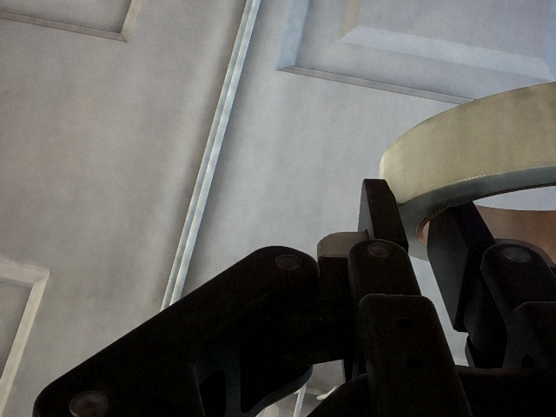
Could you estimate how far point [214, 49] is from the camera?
42.9 cm
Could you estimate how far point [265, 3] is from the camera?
44.0 cm
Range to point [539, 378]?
9.8 cm
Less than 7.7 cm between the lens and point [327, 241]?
no
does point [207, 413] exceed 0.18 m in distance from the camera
no
